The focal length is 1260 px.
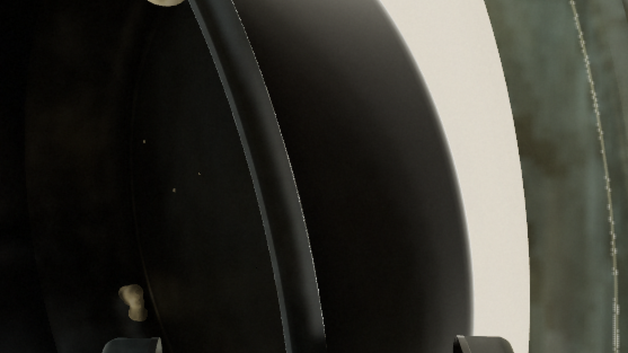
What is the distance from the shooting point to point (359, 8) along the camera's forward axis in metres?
0.21

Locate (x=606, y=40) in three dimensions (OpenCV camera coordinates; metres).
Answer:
(0.042, -0.019, 0.180)

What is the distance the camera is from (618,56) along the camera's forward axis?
0.589ft

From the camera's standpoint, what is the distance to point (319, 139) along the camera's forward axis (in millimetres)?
187

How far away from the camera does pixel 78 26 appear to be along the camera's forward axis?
0.29 m

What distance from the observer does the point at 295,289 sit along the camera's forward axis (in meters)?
0.16

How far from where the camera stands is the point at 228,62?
16.6cm

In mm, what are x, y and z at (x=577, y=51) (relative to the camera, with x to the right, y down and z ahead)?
(39, -19, 187)

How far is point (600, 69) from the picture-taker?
0.18m

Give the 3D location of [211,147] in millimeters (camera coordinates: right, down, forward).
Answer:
(-23, -6, 276)

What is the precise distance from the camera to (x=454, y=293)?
20.7 cm

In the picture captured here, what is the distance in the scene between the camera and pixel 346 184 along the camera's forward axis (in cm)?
18.8
